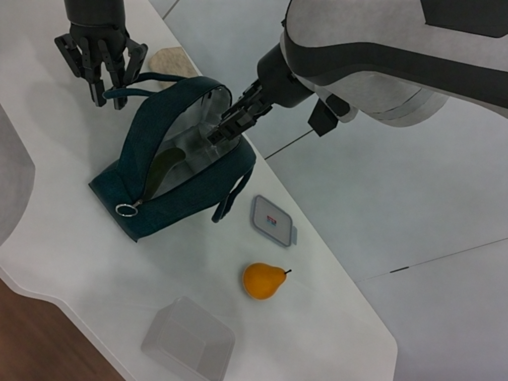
Q: Across, is the orange yellow pear bigger than 4 cm?
A: Yes
Q: Can you see whether the clear lunch box at (168, 343) or the lunch box lid is farther from the camera?
A: The lunch box lid
Q: the dark teal bag or the orange yellow pear nearer to camera
A: The dark teal bag
